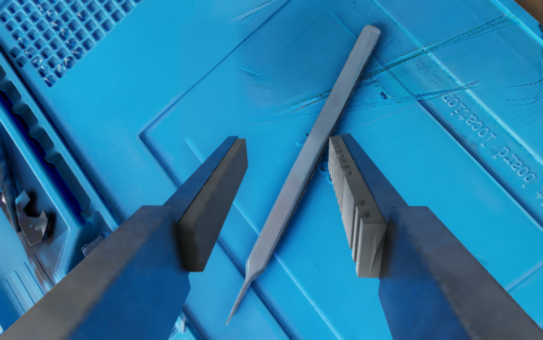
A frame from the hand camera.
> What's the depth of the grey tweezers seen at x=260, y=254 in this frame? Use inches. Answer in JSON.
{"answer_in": 4.8}
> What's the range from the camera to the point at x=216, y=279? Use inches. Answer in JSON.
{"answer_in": 5.3}
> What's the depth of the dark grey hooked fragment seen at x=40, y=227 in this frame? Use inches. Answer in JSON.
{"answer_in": 5.7}
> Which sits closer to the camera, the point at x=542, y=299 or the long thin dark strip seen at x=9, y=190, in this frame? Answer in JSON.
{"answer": "point at x=542, y=299"}
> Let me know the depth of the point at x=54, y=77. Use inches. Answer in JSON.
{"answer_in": 6.3}
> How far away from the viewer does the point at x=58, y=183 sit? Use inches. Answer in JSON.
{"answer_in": 5.8}
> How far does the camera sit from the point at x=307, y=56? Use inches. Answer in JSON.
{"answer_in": 5.3}
